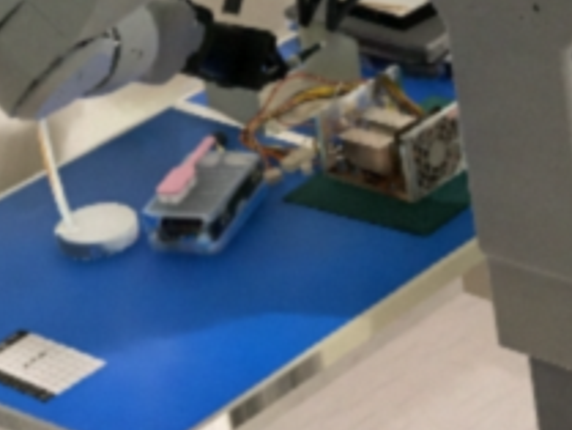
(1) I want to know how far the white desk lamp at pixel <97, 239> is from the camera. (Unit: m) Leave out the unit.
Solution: 3.18
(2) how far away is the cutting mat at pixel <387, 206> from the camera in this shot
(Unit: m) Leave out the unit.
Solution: 3.18
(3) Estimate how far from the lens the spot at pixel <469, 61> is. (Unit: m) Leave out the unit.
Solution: 2.82
